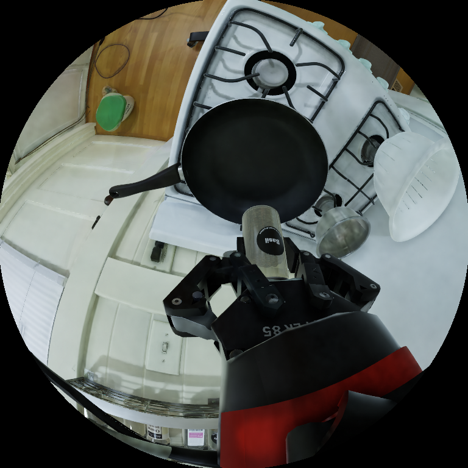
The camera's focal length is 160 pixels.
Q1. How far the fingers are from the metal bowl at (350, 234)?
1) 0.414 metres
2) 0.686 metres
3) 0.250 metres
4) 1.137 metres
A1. 1

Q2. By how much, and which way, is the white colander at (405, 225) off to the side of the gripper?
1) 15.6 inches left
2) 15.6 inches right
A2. 2

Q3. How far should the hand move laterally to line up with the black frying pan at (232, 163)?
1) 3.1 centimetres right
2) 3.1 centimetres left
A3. 2

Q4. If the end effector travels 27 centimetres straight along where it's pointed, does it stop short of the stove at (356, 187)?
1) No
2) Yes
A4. 1

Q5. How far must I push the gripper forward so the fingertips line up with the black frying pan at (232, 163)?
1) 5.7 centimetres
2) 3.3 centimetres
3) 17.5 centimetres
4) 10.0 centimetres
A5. 3

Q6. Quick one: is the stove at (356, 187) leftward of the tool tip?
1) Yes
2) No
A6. 2

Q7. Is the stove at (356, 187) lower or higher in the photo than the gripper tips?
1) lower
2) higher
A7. 2

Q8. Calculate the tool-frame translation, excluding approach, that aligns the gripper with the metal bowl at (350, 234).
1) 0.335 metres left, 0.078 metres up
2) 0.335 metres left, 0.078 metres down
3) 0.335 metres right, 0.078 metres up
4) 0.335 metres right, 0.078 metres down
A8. 4

